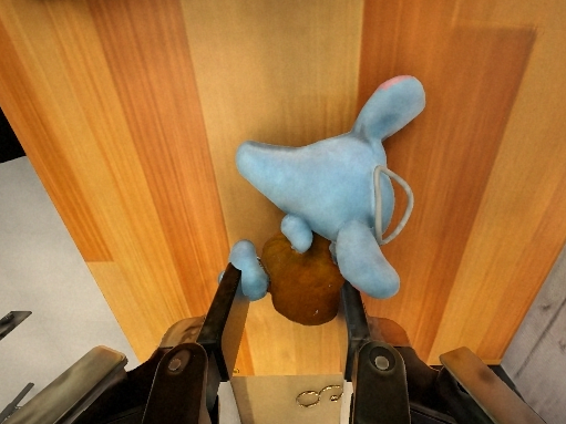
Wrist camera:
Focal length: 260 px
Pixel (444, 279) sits 13.4 centimetres from the camera.
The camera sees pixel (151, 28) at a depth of 9.2 centimetres.
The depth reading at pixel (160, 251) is 13.8 centimetres.
